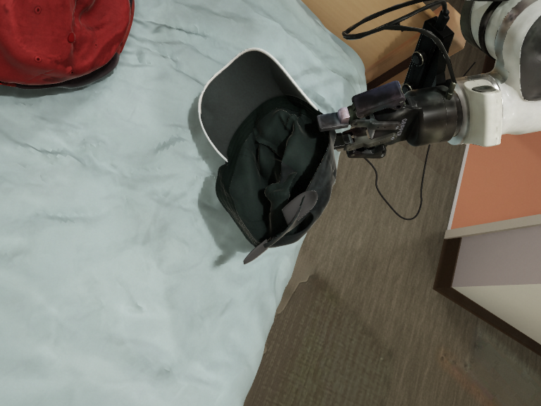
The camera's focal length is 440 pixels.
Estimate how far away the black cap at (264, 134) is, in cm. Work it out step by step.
True size: about 26.8 cm
Opposite edges: (233, 57), (304, 234)
Size in pixels = sqrt((304 - 233)^2 + (234 - 57)^2) = 191 px
Distance = focal length * true size / size in pixels = 440 * 26.8 / 191 = 61.7 cm
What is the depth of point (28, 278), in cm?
54.7
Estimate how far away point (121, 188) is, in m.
0.653
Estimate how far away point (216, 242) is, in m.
0.681
